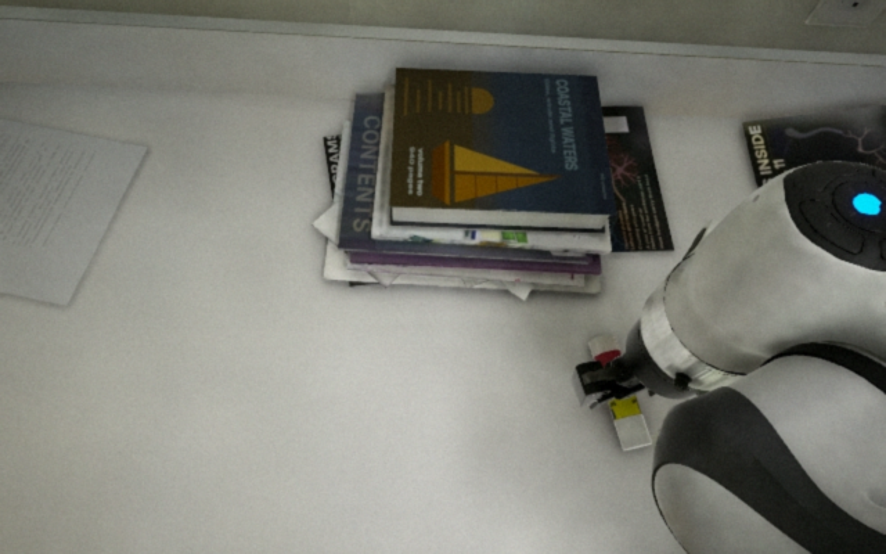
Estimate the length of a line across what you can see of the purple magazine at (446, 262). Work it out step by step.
Physical size: about 27.7 cm
Edges: (350, 261), (600, 264)
Apparent size = sqrt((600 - 350)^2 + (264 - 261)^2) = 250 px
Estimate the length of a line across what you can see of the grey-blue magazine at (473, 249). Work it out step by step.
Physical size: about 23.9 cm
Edges: (375, 245), (592, 256)
Apparent size = sqrt((592 - 375)^2 + (256 - 245)^2) = 217 px
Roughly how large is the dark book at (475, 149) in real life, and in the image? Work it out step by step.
Physical size: about 23.7 cm
Edges: (391, 146), (607, 154)
Apparent size = sqrt((607 - 391)^2 + (154 - 146)^2) = 216 px
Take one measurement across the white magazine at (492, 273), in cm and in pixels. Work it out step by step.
Physical size: about 25.1 cm
Edges: (357, 264), (584, 280)
Apparent size = sqrt((584 - 357)^2 + (280 - 264)^2) = 228 px
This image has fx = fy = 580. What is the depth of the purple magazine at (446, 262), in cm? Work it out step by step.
Depth = focal length * physical size / apparent size = 580 * 27.7 / 250 = 64.3 cm
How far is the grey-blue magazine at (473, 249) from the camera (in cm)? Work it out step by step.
Depth = focal length * physical size / apparent size = 580 * 23.9 / 217 = 63.9 cm
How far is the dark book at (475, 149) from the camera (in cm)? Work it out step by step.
Depth = focal length * physical size / apparent size = 580 * 23.7 / 216 = 63.6 cm
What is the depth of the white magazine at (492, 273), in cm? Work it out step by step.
Depth = focal length * physical size / apparent size = 580 * 25.1 / 228 = 63.9 cm
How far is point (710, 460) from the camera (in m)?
0.26
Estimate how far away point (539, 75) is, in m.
0.68
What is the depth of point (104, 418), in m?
0.58
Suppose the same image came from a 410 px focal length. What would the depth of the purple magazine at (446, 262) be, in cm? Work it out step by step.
Depth = focal length * physical size / apparent size = 410 * 27.7 / 250 = 45.4 cm
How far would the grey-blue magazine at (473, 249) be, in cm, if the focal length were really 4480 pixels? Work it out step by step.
Depth = focal length * physical size / apparent size = 4480 * 23.9 / 217 = 493.4 cm
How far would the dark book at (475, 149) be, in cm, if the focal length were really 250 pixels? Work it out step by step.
Depth = focal length * physical size / apparent size = 250 * 23.7 / 216 = 27.4 cm
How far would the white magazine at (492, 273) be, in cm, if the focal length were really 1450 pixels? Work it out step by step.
Depth = focal length * physical size / apparent size = 1450 * 25.1 / 228 = 159.6 cm
